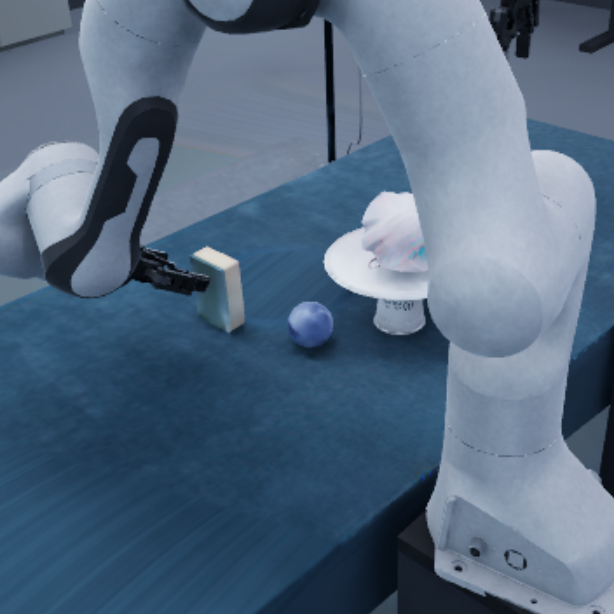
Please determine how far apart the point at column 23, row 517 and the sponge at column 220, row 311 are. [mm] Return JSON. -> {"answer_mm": 400}
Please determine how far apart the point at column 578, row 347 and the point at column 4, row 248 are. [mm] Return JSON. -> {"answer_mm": 750}
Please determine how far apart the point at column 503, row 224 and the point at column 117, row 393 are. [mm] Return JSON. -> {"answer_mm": 664}
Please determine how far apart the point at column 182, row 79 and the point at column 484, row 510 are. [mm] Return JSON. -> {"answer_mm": 497}
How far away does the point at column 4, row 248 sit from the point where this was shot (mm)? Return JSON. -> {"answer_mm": 1006}
